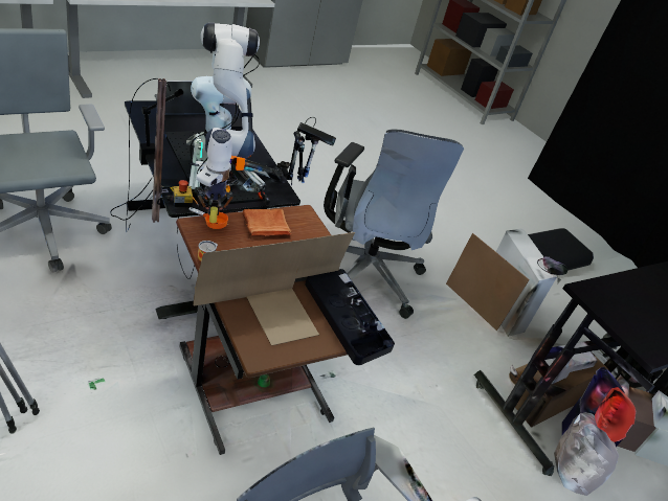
Input: What's the depth to the black rectangular slab at [352, 305]? Report lengths in metres.
Output: around 2.42 m
Input: What's the depth to the cardboard sheet at [275, 310]? Report lengths in metres.
Output: around 2.38 m
Input: What's the depth to the orange folded towel at [254, 222]? Report lengths in metres.
Output: around 2.54 m
Input: What's the depth to the office chair at [421, 175]? Report lengths in metres.
Output: around 2.90 m
Input: What's the depth to the emergency stop button at [181, 199]? Report lengths in metres.
Output: around 2.60 m
Input: What's the depth to the spot at [172, 175]? Report lengths in metres.
Output: around 2.79 m
Input: The spot at [217, 349] — depth? Report lengths in metres.
Output: around 2.91 m
Input: distance camera the spot at [73, 171]
Report lengths in metres.
Output: around 3.03 m
